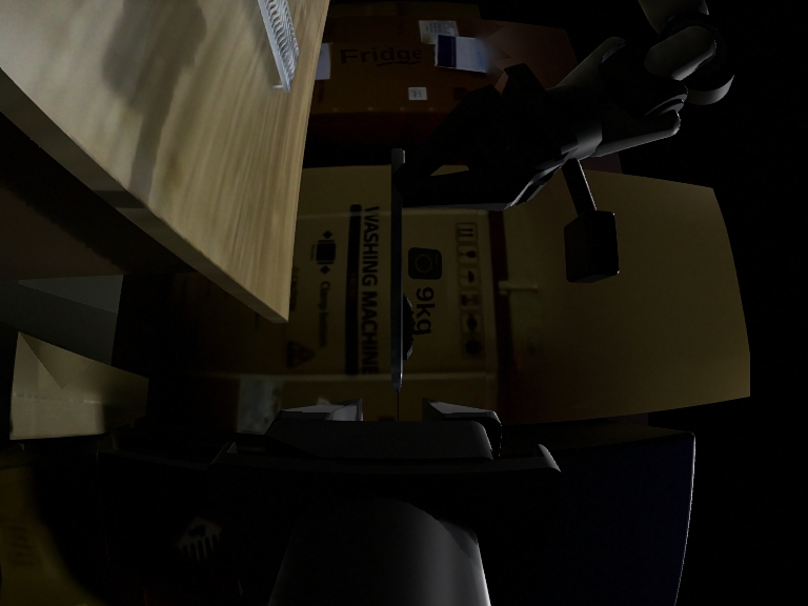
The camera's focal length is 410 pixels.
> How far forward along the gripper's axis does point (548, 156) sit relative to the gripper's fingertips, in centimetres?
4.2 centimetres.
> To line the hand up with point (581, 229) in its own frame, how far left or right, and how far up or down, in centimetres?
Right 11.9 centimetres and up 9.2 centimetres.
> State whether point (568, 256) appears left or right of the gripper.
Right.
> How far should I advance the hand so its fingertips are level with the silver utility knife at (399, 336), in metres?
0.036 metres.
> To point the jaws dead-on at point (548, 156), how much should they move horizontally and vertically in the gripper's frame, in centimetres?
Right 9.1 centimetres and up 13.5 centimetres.
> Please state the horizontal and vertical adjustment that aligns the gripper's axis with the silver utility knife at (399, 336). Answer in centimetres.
Right 0.3 centimetres and up 2.9 centimetres.
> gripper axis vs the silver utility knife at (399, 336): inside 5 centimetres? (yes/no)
Yes.
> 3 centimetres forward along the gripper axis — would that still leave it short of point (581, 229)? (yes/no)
Yes.
